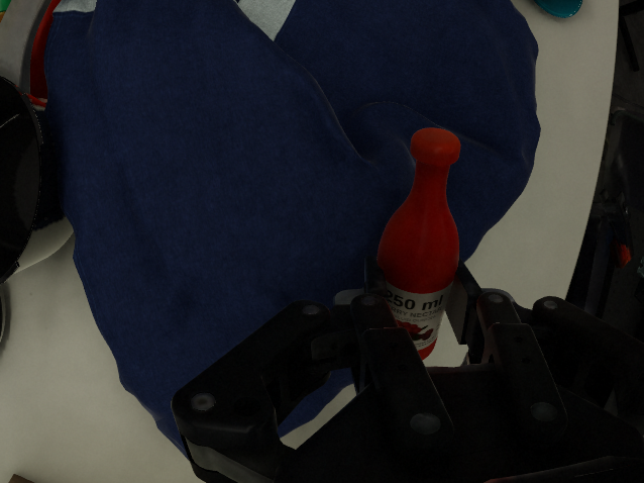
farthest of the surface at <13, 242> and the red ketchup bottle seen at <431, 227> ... the surface at <13, 242>
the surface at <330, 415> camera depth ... 30.3 centimeters
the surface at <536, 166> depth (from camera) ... 32.4 centimeters
